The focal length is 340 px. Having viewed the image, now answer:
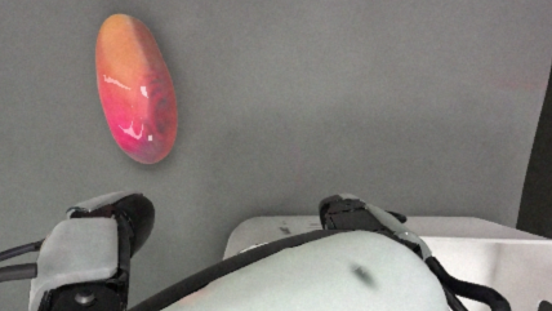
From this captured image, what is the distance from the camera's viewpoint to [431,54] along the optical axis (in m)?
0.322

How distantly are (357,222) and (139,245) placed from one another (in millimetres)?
101

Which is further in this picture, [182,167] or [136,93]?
[182,167]

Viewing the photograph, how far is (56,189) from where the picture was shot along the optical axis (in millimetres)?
307

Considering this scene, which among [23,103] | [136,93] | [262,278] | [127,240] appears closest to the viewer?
[262,278]

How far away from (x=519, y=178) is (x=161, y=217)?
0.342 metres

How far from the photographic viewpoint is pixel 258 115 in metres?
0.315

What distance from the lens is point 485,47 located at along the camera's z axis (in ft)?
1.068

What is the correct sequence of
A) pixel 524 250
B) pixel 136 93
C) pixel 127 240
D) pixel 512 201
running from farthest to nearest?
pixel 512 201, pixel 524 250, pixel 136 93, pixel 127 240

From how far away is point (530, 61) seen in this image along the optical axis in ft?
1.089

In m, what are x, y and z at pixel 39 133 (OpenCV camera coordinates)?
(-0.226, -0.021, 0.296)

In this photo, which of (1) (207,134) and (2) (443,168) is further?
(2) (443,168)

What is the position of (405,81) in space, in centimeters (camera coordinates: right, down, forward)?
(11.1, -6.4, 32.4)

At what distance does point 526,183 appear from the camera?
0.599 m

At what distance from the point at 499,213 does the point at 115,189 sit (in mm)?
374

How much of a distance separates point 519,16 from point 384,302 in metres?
0.343

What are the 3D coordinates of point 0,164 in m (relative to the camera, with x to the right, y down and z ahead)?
(-0.270, 0.009, 0.297)

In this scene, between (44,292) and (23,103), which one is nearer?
(44,292)

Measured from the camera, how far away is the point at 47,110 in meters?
0.293

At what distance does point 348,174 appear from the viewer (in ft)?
1.098

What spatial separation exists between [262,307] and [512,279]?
0.365 m

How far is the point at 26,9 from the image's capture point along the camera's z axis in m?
0.276

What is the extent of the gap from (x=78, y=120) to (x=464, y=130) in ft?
1.173
